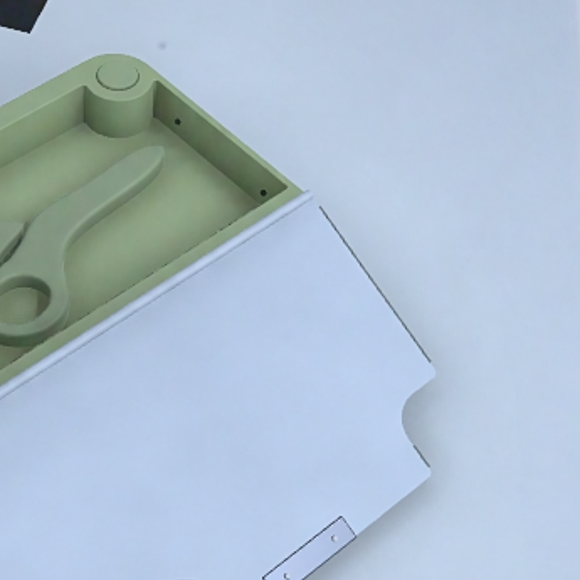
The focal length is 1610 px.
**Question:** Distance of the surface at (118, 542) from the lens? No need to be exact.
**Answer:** Approximately 44 cm.

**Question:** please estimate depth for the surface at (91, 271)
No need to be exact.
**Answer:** Approximately 49 cm.

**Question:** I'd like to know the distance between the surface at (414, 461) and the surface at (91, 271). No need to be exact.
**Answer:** Approximately 11 cm.

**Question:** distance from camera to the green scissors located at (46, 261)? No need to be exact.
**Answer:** Approximately 48 cm.

